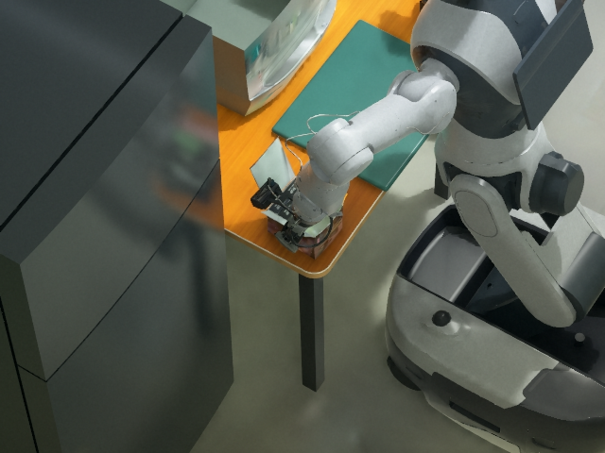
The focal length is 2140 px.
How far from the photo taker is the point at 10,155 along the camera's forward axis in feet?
13.445

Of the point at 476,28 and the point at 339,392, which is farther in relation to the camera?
the point at 339,392

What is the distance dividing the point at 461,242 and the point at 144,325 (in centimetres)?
116.9

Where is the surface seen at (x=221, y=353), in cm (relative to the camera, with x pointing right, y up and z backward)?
(-20.1, -31.7, -533.2)

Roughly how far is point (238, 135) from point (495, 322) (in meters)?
0.837

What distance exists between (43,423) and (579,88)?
7.195 ft

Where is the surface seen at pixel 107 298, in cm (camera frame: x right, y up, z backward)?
(-40.2, -14.9, -441.2)

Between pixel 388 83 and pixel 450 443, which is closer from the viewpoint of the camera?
pixel 388 83

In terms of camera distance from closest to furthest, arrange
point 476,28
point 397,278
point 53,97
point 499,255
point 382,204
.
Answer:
point 53,97 < point 476,28 < point 499,255 < point 397,278 < point 382,204

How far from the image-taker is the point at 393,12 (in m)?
5.290

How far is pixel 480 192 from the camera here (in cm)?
489.4

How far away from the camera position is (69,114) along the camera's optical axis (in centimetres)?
414.7

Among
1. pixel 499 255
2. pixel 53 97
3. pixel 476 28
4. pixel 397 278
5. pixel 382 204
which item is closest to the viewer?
pixel 53 97

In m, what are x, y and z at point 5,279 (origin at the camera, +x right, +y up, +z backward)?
(-0.565, -0.101, -4.067)

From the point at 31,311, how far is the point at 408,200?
1978 millimetres

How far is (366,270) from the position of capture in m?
5.792

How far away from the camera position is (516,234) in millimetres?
4975

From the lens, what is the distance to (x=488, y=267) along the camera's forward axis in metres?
5.584

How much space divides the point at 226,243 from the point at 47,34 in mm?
1677

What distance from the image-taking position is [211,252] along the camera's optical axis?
16.040 ft

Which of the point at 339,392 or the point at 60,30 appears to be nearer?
the point at 60,30

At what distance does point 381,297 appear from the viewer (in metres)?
5.746

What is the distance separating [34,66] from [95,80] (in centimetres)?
12.6
